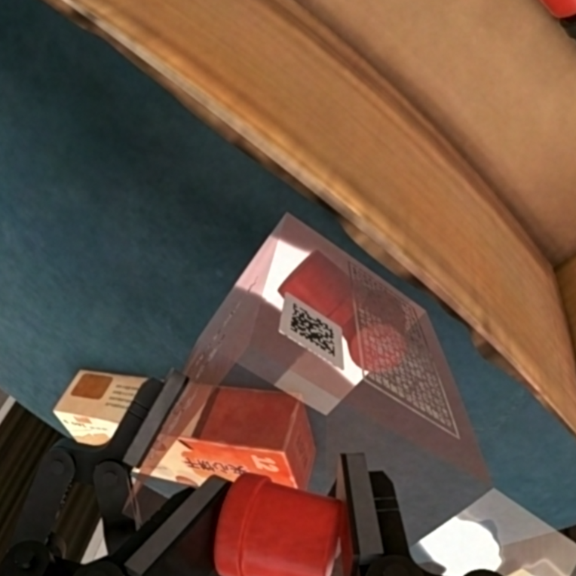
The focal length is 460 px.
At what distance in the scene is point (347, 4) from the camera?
0.171m

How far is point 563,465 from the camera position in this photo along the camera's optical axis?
335 mm

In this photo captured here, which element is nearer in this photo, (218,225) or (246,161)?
(246,161)

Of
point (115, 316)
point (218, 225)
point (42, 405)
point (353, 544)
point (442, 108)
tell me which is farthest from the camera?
point (42, 405)

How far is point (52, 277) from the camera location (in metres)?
0.333

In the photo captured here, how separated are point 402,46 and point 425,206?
0.090 metres

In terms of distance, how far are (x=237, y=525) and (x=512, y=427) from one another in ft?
0.968

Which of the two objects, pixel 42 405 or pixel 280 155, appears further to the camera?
pixel 42 405

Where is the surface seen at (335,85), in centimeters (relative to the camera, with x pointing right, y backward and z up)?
(1.6, -14.7, 7.0)

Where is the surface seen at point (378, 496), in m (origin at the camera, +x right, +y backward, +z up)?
(0.023, -0.106, -0.053)

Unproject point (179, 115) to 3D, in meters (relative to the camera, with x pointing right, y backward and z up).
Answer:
(-0.058, -0.227, 0.092)

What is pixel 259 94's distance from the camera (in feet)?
0.369

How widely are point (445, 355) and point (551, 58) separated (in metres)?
0.194

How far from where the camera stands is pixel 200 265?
289 mm

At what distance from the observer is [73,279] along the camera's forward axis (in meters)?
0.328

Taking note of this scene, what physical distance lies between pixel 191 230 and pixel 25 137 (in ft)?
0.430

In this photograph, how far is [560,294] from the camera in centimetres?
20.8

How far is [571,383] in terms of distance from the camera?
0.158 m

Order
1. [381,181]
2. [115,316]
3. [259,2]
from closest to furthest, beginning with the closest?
[381,181], [259,2], [115,316]

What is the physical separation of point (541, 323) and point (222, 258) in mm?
188

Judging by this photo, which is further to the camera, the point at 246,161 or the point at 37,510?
the point at 246,161

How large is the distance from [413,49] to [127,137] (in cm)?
16.1

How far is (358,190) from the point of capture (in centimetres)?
11.6
